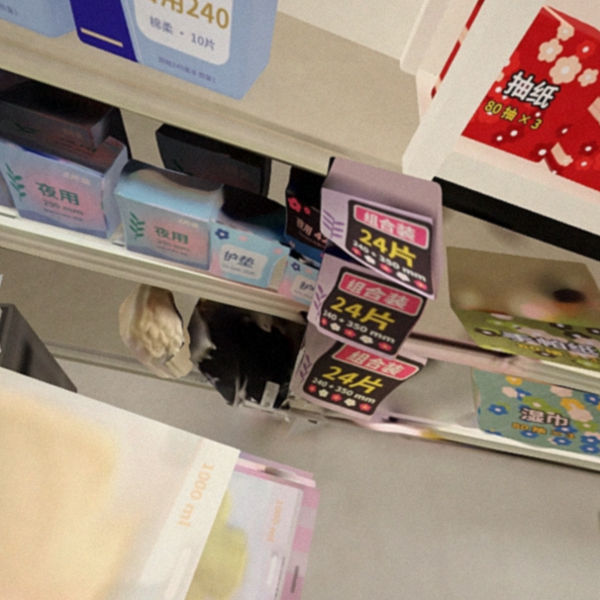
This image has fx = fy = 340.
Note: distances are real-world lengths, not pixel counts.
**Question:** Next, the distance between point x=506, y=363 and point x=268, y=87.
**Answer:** 57.5cm

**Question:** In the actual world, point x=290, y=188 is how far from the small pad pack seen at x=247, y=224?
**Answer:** 8.6cm

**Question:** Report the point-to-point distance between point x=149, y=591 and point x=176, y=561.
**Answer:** 2.3cm

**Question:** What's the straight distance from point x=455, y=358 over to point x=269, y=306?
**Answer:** 33.7cm

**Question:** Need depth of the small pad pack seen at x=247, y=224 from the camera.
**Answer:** 48.6cm

